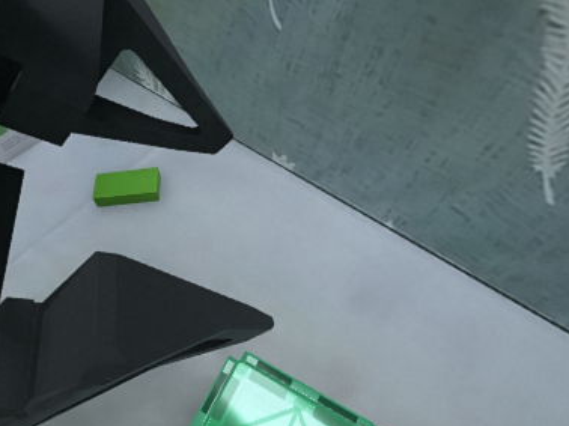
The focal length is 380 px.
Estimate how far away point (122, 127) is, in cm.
15.8
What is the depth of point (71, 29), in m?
0.093
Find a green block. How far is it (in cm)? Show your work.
Position in the image: (109, 185)
Opposite edges: (93, 191), (161, 183)
Size in the image = sqrt((161 - 93)**2 + (191 - 183)**2) = 68 px
Physical size ~ 6.1 cm
Depth = focal length * physical size / size in the image = 380 * 6.1 / 68 = 34.1 cm
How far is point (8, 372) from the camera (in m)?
0.065
